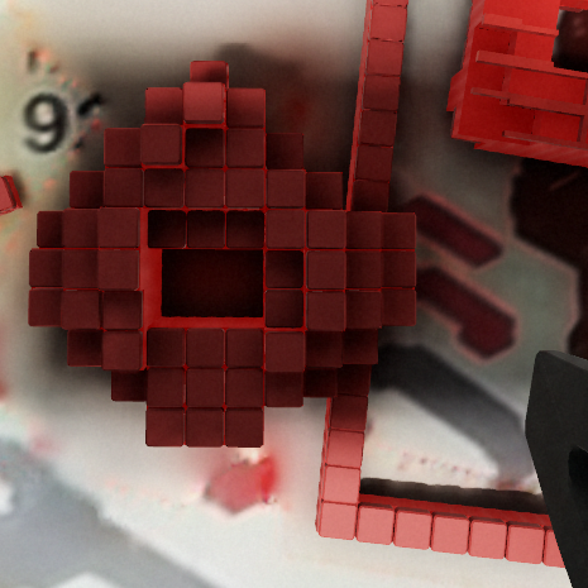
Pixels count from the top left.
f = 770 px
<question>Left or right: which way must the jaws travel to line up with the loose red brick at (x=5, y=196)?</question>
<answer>Left</answer>
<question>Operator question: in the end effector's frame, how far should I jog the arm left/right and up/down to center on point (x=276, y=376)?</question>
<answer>0.008 m right / 0.012 m down</answer>
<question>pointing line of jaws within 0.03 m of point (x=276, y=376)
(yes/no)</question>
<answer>Yes</answer>
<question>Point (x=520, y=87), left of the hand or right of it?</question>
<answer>Right</answer>
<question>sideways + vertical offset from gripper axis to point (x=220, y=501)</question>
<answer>0.003 m left / 0.047 m down</answer>
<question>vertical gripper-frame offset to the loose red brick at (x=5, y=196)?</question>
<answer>0.011 m up</answer>
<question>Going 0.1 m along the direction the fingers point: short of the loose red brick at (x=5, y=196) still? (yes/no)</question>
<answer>No</answer>
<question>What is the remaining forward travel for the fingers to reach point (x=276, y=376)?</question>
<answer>Around 0.022 m</answer>
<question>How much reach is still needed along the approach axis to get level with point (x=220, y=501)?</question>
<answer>Around 0.030 m</answer>
